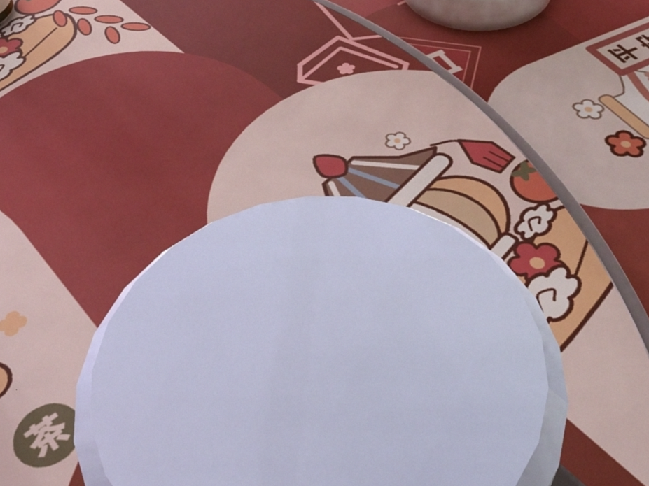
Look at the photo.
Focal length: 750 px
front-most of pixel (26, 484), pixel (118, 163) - Pixel (26, 484).
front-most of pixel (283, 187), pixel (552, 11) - Pixel (283, 187).
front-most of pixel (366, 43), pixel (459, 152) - Pixel (459, 152).
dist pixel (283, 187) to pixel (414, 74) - 0.084 meters.
